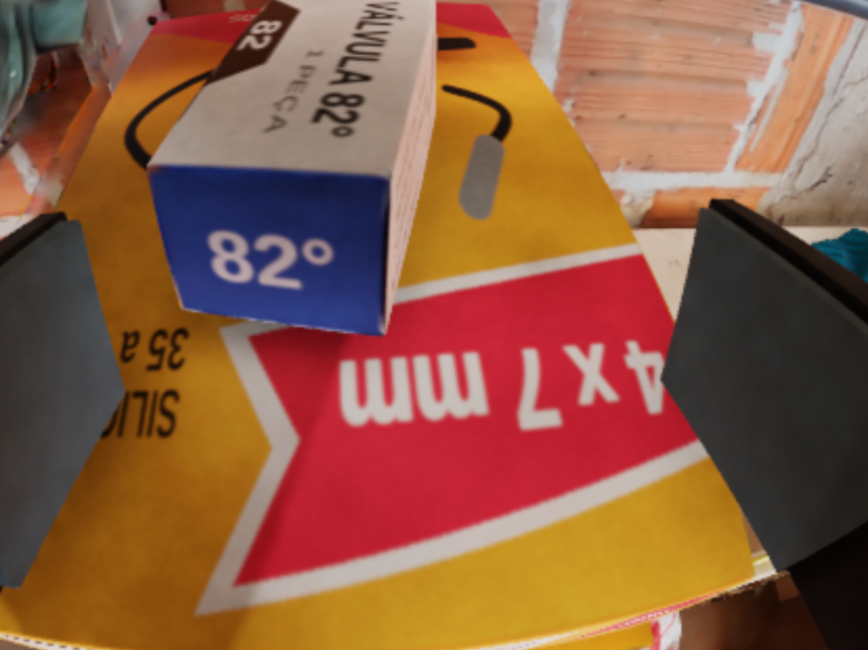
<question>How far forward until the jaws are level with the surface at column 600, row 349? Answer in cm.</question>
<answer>1.6 centimeters</answer>
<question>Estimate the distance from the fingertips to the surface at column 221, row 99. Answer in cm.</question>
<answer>4.2 centimeters</answer>
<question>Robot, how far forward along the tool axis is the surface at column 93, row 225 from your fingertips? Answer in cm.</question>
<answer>4.8 centimeters</answer>
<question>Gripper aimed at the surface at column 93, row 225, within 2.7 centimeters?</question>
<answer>Nope</answer>
